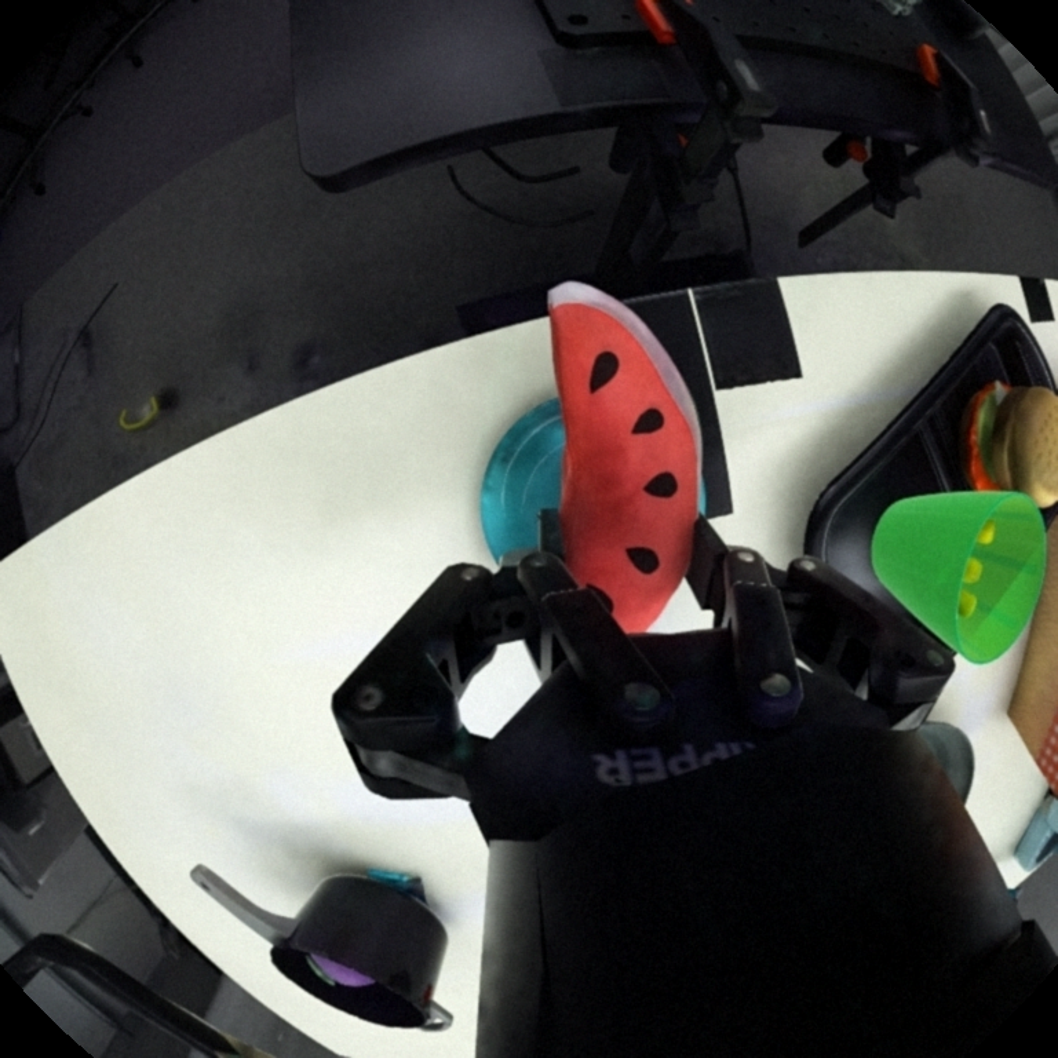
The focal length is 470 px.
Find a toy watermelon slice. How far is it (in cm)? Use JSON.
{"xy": [649, 493], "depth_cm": 14.5}
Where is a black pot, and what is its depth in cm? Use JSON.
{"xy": [354, 920], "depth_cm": 20.9}
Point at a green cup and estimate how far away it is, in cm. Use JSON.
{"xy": [923, 542], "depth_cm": 15.7}
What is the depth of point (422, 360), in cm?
19.9
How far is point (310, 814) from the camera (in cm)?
25.3
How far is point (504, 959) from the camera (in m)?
0.039
